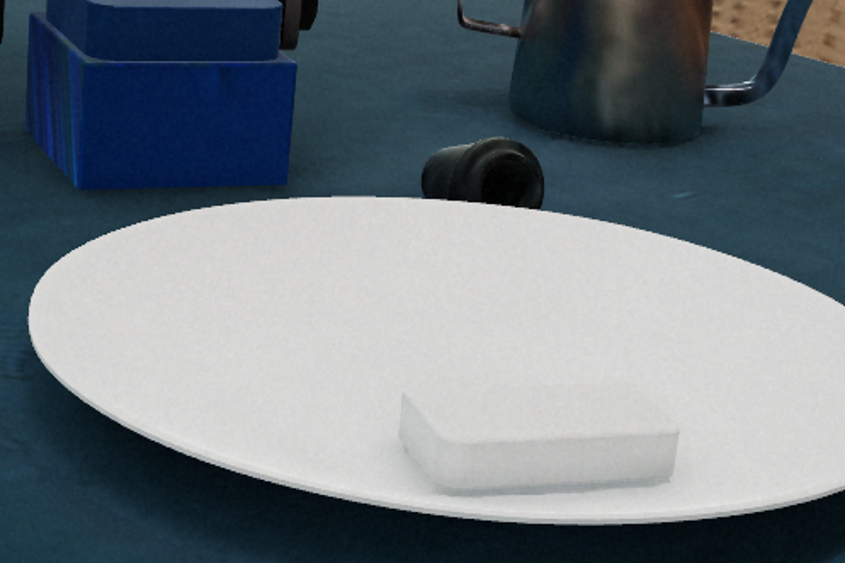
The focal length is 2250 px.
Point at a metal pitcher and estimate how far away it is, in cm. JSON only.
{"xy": [643, 29], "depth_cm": 76.0}
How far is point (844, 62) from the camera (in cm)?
168.6
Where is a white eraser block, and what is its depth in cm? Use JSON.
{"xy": [604, 436], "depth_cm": 48.4}
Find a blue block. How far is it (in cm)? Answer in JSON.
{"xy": [114, 72], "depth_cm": 65.0}
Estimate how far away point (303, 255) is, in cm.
59.3
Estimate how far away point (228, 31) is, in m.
0.663
